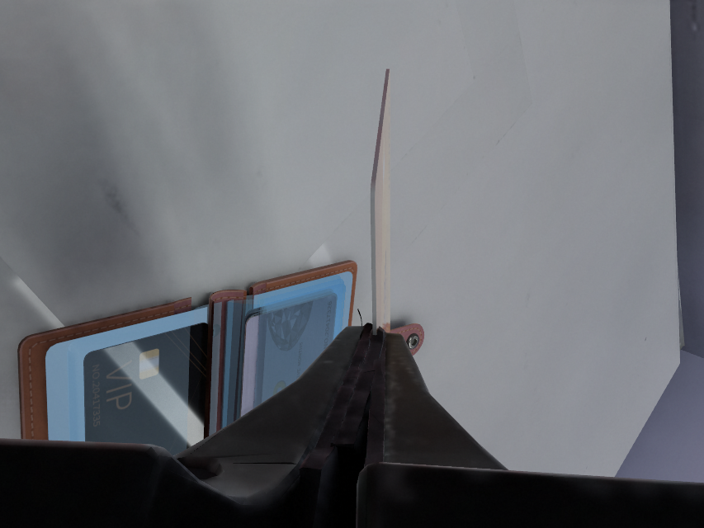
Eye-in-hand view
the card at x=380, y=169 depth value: 5.2 inches.
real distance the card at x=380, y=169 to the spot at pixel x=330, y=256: 8.7 inches.
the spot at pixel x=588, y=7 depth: 18.5 inches.
